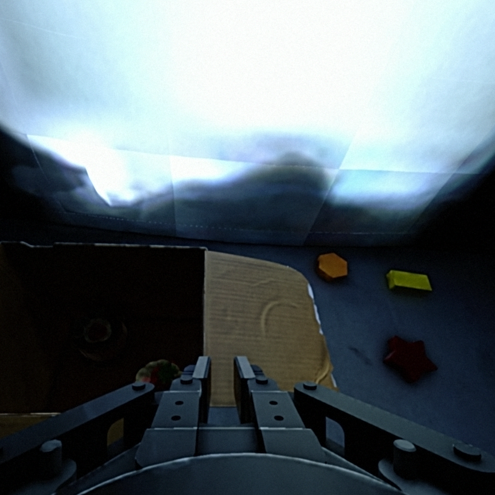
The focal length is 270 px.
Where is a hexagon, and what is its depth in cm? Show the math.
Pixel: (331, 270)
Edges: (318, 258), (344, 277)
Size in the image = √((344 - 318)² + (277 - 258)²) = 32 px
True size ≈ 5.2 cm
Depth = focal length · true size / size in the image = 270 · 5.2 / 32 = 43.9 cm
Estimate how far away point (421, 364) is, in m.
0.366
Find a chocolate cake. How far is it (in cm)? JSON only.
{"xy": [99, 347], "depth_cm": 31.3}
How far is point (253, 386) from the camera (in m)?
0.108
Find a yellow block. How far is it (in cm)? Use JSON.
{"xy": [403, 284], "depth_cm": 43.6}
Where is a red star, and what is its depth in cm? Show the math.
Pixel: (413, 359)
Edges: (391, 367), (424, 347)
Size in the image = √((424 - 391)² + (367 - 347)²) = 39 px
True size ≈ 5.6 cm
Depth = focal length · true size / size in the image = 270 · 5.6 / 39 = 38.8 cm
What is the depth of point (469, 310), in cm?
43.7
